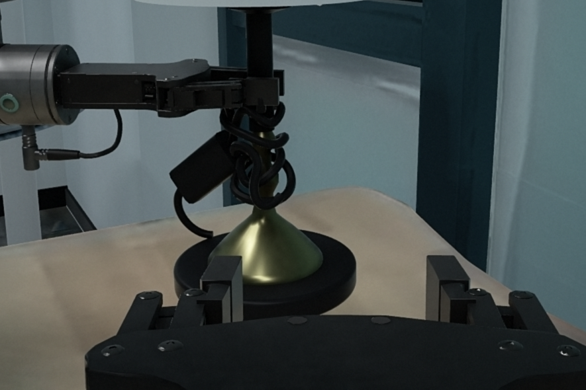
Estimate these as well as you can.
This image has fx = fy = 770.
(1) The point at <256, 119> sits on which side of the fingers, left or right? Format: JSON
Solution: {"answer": "left"}
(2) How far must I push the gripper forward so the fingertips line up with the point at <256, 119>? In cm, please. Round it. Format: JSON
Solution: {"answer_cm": 32}
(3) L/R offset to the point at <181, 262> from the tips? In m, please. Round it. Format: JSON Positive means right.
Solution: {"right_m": -0.11}
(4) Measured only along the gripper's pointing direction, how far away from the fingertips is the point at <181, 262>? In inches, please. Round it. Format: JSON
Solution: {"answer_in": 14}
